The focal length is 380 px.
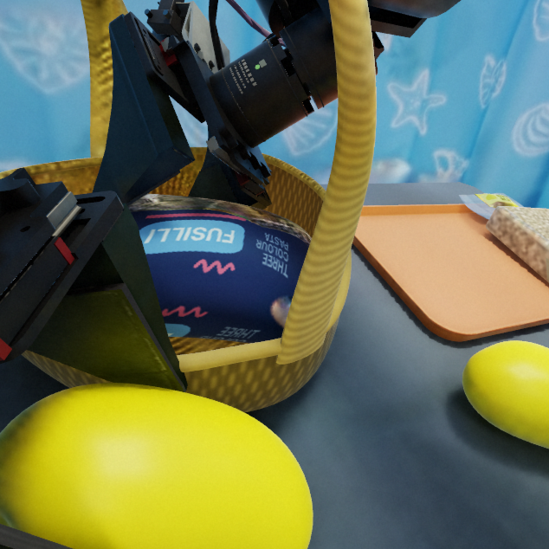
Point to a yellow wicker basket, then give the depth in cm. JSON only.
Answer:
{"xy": [317, 297], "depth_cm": 16.0}

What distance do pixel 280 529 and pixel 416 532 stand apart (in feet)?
0.293

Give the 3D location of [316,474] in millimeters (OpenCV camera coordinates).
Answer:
(24, 103, 205)

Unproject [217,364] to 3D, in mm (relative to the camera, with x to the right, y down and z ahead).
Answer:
(-22, 37, 164)

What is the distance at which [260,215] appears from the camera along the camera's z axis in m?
0.279

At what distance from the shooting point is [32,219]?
97 mm

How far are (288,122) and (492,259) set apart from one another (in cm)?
29.2

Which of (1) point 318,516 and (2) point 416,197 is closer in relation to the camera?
(1) point 318,516

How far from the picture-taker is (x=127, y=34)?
221 mm

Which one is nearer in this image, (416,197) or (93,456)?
(93,456)

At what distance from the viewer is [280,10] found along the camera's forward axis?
24.8cm

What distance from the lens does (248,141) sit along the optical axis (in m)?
0.264

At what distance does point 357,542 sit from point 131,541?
0.371 feet

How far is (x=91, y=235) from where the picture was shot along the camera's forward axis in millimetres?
110

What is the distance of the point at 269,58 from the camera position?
23.3cm

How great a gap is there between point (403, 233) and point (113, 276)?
365 millimetres

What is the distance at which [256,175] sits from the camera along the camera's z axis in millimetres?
274

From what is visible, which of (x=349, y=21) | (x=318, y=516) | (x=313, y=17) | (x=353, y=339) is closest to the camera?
(x=349, y=21)

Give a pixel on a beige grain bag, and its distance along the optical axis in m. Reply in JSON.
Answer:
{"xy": [526, 229], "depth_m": 0.392}
